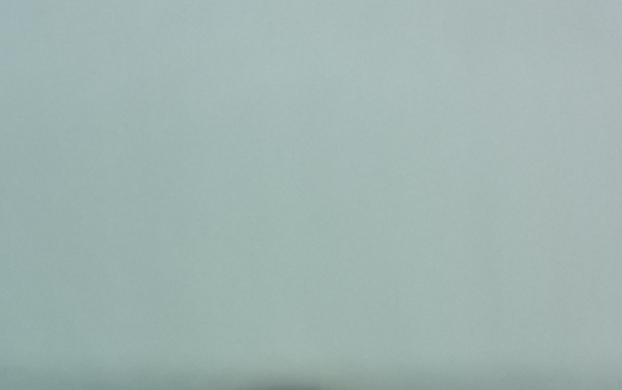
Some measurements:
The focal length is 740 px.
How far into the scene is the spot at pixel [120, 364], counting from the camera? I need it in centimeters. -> 9.8
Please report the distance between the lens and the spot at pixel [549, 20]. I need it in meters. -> 0.078
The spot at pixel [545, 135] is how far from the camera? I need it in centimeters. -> 8.4
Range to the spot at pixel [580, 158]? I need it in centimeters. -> 8.6
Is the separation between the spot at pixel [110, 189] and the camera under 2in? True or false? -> False.
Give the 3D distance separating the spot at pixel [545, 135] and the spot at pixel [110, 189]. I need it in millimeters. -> 50
